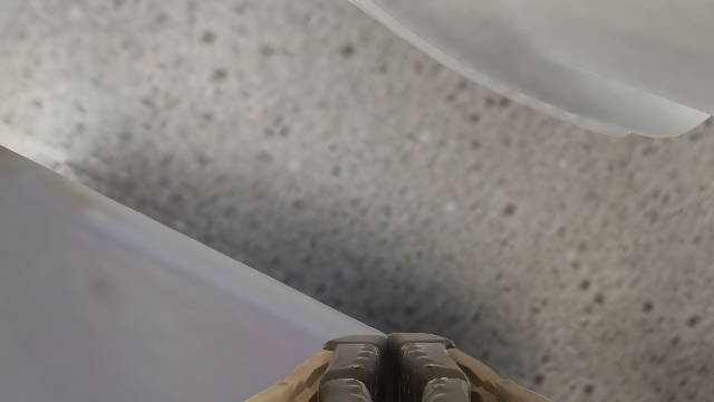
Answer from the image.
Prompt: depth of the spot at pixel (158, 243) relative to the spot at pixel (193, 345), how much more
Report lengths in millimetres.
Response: 45

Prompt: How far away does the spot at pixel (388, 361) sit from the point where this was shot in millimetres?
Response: 201

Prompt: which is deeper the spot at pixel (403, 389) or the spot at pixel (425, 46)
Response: spot at pixel (425, 46)

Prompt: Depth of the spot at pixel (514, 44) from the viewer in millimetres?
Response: 586

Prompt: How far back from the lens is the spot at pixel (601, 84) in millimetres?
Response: 623

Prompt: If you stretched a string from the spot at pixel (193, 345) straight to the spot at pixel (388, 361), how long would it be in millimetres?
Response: 58

